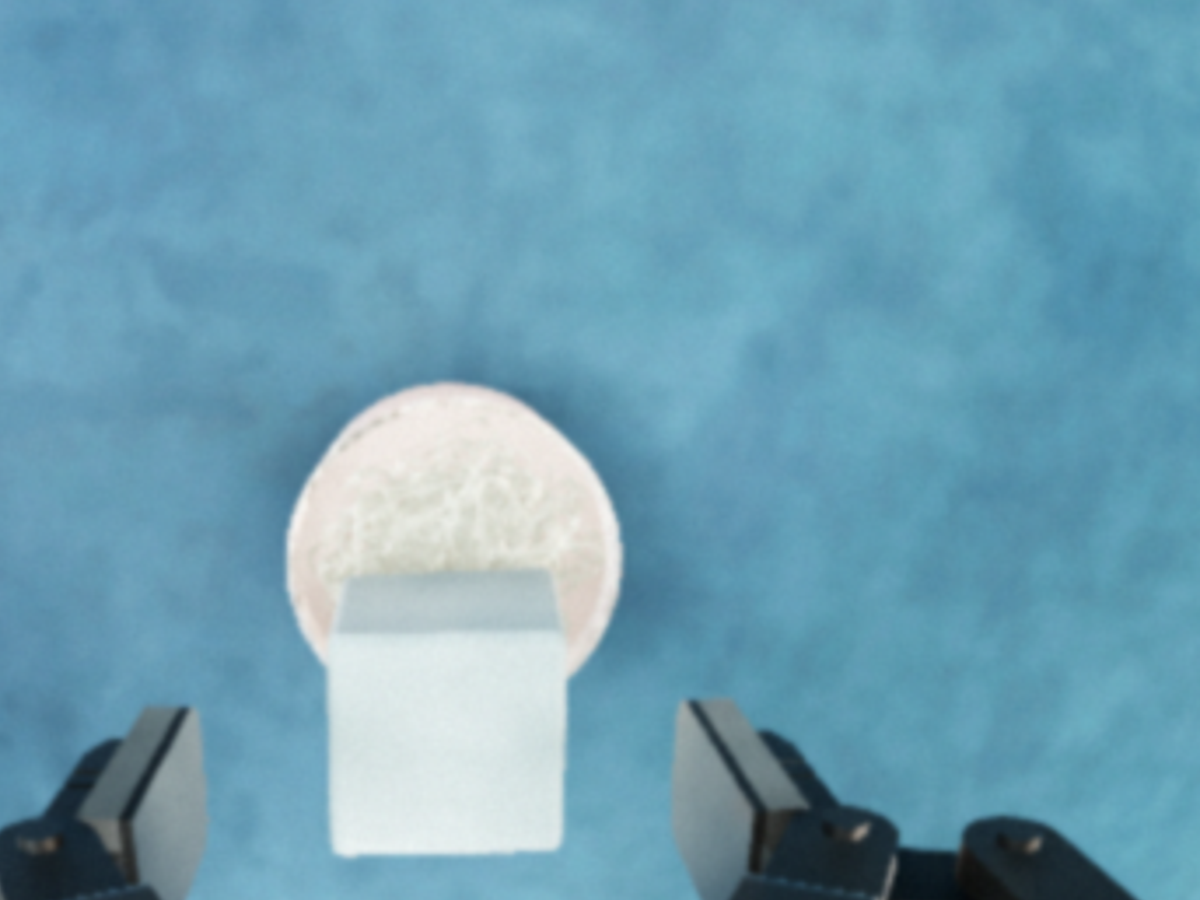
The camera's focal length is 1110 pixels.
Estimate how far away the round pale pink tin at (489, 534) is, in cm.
19.6
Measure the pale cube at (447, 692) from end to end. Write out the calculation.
Real size ≈ 4.8 cm
Opposite edges: (447, 571), (447, 853)
Size in the image = 853 - 571 = 282 px
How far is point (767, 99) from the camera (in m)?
0.22
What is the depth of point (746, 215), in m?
0.22
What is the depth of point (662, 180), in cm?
21.9
